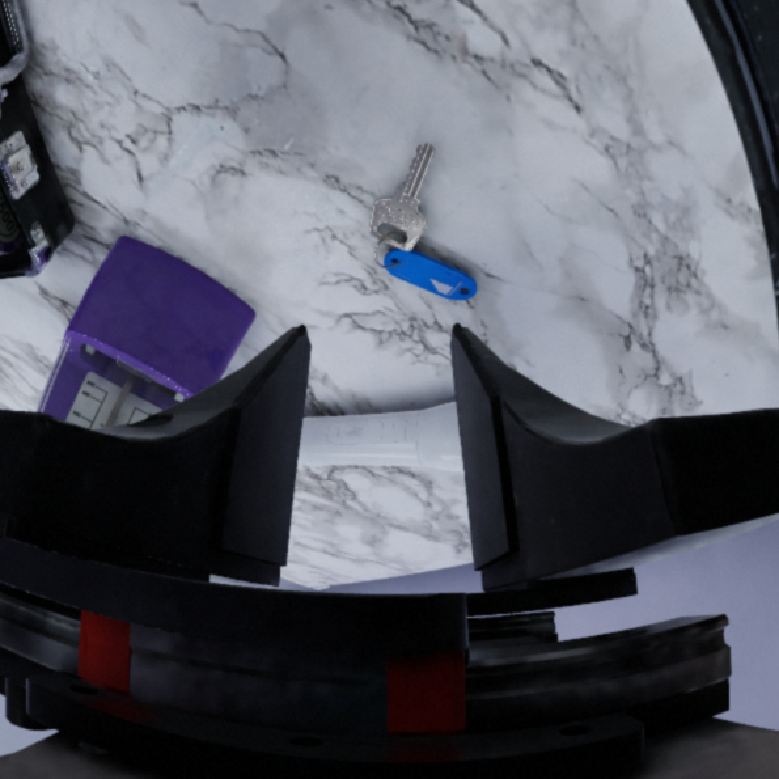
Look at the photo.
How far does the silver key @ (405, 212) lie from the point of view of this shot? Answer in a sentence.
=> The distance between the lens and the silver key @ (405, 212) is 20.0 cm.
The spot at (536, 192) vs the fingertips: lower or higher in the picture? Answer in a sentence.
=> In the picture, the spot at (536, 192) appears higher than the fingertips.
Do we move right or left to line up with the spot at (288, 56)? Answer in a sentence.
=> For alignment with the spot at (288, 56), the direction of travel is left.
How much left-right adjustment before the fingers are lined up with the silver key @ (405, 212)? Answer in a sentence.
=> The lateral move that lines the hand up with the silver key @ (405, 212) is 0.9 cm to the right.
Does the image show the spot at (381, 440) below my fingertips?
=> Yes.
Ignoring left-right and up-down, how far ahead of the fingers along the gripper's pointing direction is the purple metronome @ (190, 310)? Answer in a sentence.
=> Counting only the direction the gripper points, the purple metronome @ (190, 310) is ahead of the jaw tips by 5.0 cm.
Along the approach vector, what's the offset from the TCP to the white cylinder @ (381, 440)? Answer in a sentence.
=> Measured along the approach axis, the fingertips are short of the white cylinder by 1.7 cm.
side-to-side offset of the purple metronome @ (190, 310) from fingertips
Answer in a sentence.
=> The left/right displacement of the purple metronome @ (190, 310) relative to the tool tip is 9.9 cm to the left.
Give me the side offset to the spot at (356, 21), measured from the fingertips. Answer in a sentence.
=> Seen from the wrist camera, the spot at (356, 21) is offset from the fingertips by 0.9 cm to the left.
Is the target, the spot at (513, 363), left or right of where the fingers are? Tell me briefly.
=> The spot at (513, 363) is positioned to the gripper's right.
